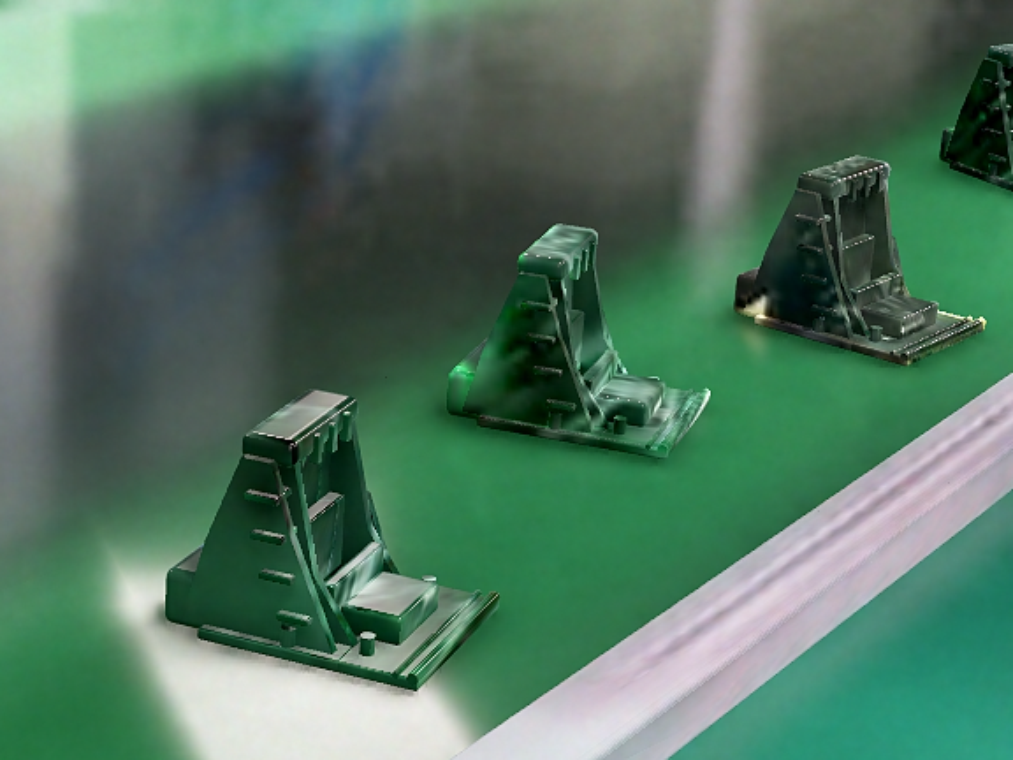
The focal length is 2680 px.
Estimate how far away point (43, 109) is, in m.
1.171
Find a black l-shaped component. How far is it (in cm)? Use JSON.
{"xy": [823, 294], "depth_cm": 91.7}
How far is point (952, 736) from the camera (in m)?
0.645
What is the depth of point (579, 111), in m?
1.217
